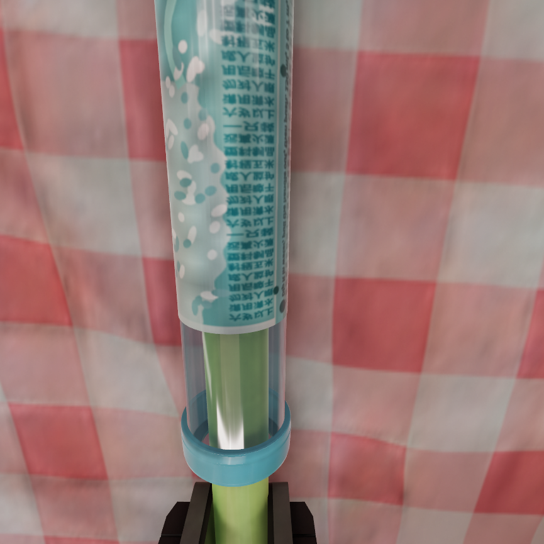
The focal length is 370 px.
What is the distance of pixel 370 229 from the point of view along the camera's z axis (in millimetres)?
109

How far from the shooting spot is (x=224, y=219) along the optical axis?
0.239 ft

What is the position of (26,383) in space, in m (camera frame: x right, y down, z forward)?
(-0.083, 0.038, 0.123)

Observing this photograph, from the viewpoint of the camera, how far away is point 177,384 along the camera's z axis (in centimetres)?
12.4

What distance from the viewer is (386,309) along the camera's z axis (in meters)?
0.117

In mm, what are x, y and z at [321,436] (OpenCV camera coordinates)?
(18, 58, 131)

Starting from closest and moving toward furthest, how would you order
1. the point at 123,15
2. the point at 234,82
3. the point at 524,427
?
the point at 234,82 → the point at 123,15 → the point at 524,427

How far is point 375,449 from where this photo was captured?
133 millimetres

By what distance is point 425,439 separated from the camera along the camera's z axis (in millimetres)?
132

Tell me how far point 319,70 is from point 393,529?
0.538 feet

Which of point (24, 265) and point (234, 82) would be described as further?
point (24, 265)

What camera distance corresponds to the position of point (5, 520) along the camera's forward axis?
14.1cm

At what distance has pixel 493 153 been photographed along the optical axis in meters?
0.103

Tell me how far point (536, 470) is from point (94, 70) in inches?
7.70

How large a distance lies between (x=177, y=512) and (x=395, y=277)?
0.098 meters

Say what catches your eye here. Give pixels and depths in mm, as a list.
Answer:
- toy water gun [241, 177]: 71 mm

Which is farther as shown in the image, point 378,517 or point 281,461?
point 378,517

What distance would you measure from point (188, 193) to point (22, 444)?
0.121 m
